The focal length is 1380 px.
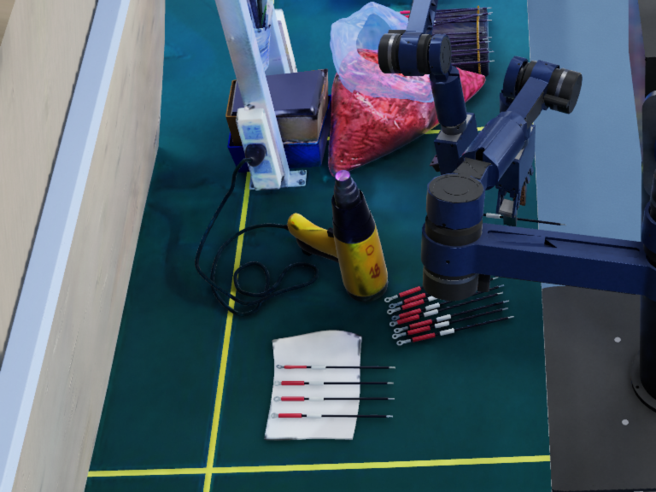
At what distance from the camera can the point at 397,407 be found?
2282mm

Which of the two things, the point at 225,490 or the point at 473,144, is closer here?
the point at 473,144

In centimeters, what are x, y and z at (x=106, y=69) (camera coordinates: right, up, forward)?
(-25.8, 20.5, 160.6)

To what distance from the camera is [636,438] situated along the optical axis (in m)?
2.58

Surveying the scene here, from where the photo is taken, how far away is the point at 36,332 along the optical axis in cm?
135.4

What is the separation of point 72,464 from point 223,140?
0.91 m

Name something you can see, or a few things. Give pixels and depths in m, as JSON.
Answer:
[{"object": "white post", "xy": [250, 70], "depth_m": 2.436}, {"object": "black power cord", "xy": [226, 243], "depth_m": 2.566}, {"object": "wire", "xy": [296, 415], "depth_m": 2.288}, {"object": "white socket box", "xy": [251, 126], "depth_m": 2.500}]

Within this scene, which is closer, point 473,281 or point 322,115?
point 473,281

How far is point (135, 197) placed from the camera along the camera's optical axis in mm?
2455

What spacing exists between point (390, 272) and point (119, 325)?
497mm

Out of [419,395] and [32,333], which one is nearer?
[32,333]

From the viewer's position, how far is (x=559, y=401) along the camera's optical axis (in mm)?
2666

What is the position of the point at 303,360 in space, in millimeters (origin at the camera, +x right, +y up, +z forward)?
(-42, -196, 2371)

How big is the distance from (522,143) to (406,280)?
0.61 meters

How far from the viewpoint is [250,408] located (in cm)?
232.9

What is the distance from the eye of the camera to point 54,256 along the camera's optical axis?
55.81 inches

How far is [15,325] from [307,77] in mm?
1353

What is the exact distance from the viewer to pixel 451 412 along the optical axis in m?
2.26
